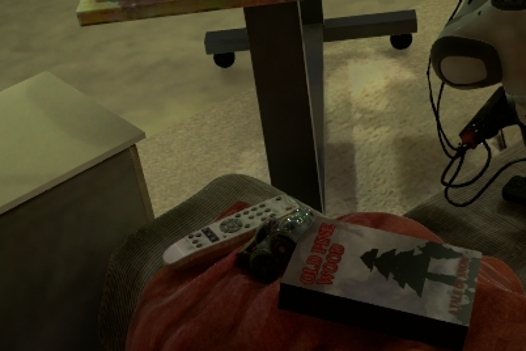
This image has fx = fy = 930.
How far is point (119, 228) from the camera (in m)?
1.194
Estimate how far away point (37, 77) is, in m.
1.303
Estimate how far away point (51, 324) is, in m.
1.193
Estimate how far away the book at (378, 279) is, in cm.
84.6
